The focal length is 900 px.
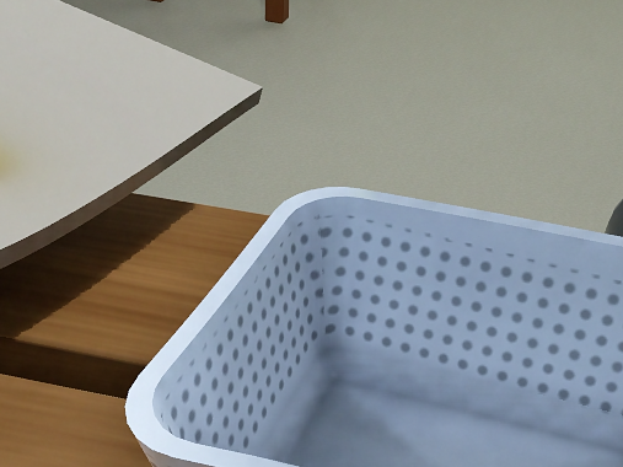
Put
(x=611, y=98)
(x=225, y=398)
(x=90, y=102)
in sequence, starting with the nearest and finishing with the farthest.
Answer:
1. (x=225, y=398)
2. (x=90, y=102)
3. (x=611, y=98)

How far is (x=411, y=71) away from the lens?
1434 mm

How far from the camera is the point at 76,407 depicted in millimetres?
185

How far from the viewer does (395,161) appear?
1191 millimetres

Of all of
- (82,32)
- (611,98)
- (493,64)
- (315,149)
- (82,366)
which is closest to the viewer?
(82,366)

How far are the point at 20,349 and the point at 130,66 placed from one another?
0.09m

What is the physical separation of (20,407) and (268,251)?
0.206 ft

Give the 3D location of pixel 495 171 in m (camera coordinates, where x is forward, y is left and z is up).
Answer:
(1.182, -0.241, 0.081)

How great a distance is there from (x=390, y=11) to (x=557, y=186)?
0.63 metres

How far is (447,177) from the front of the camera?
1163 millimetres

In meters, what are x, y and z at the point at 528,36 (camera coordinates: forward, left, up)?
(1.584, -0.381, 0.345)

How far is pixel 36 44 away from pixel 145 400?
143 mm

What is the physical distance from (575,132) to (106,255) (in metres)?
1.15

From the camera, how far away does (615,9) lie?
5.641 feet

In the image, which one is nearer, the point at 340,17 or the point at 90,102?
the point at 90,102

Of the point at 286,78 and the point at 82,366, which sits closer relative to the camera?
the point at 82,366

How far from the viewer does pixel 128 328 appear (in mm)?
206

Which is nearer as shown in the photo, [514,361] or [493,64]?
[514,361]

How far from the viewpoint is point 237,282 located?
158mm

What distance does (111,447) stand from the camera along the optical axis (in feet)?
0.58

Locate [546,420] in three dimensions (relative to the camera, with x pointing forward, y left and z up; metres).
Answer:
(0.177, -0.046, -0.037)

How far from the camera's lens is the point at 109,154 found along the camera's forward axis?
0.720ft

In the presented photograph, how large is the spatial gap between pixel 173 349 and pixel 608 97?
1353 millimetres
